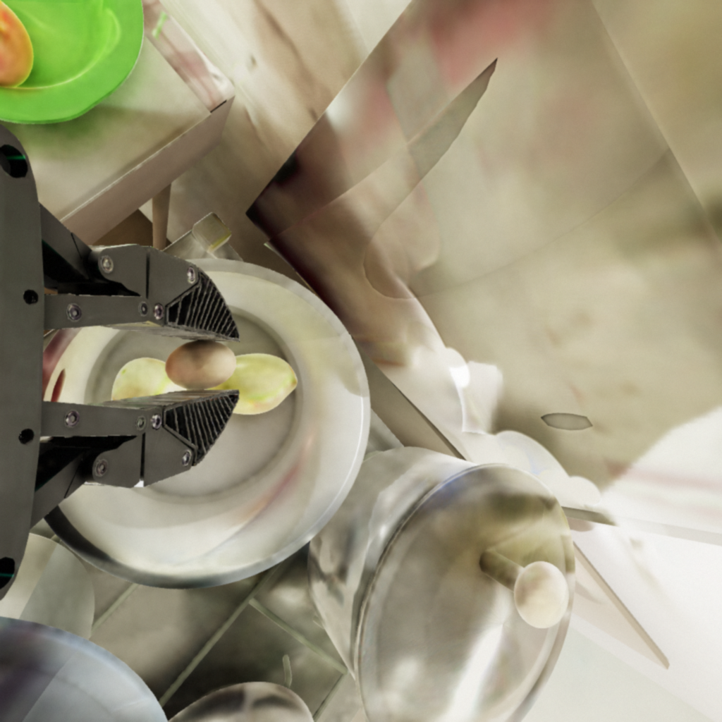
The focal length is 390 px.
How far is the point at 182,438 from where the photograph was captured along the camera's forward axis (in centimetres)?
14.1

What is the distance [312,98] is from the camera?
0.37 m

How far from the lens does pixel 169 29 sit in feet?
1.22

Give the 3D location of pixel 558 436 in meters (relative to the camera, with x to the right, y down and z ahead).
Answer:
(0.186, 0.071, 0.363)

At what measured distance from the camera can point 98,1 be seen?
330mm

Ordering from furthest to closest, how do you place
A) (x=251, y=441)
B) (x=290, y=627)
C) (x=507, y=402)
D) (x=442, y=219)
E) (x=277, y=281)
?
(x=290, y=627) → (x=507, y=402) → (x=251, y=441) → (x=442, y=219) → (x=277, y=281)

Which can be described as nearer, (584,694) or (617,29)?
(617,29)

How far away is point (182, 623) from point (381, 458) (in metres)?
0.23

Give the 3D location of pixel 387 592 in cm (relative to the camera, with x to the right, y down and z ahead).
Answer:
(1.8, 15.8, 26.3)

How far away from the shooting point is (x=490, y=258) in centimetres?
26.6

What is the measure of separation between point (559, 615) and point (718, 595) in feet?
1.56

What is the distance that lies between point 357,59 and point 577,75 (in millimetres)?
208

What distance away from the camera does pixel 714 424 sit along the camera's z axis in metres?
0.26

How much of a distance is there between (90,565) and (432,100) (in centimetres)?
42.4

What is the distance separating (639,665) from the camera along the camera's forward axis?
1.13 meters

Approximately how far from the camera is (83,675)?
0.509 feet

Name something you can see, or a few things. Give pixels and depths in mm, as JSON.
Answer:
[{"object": "large pot", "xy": [393, 496], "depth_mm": 313}]

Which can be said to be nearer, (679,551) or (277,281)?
(277,281)
